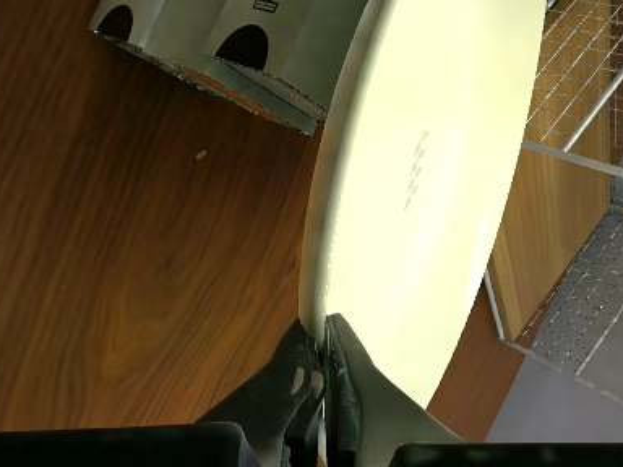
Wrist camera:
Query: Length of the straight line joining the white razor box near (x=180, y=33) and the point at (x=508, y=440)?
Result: around 633 millimetres
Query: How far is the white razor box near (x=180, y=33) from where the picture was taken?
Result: around 204 millimetres
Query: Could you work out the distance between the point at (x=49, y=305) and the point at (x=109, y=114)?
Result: around 82 millimetres
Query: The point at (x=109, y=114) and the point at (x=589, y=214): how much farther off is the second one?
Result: around 384 millimetres
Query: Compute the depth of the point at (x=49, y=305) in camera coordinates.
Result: around 266 millimetres
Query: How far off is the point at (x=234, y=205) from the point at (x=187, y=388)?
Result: around 103 millimetres
